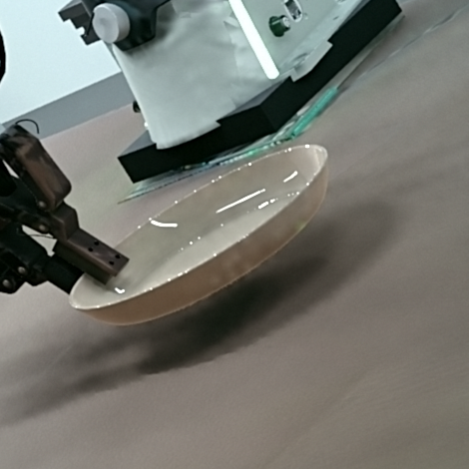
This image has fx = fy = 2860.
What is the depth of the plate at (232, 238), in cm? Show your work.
True size ~ 18.2 cm
Opposite edges: (84, 314), (328, 168)
Size in the image = sqrt((328 - 84)**2 + (314 - 168)**2) = 284 px
Depth = focal length * true size / size in the image = 2860 * 18.2 / 284 = 183.3 cm
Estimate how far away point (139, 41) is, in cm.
226.9
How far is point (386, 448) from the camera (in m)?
1.489
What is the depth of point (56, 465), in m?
1.793
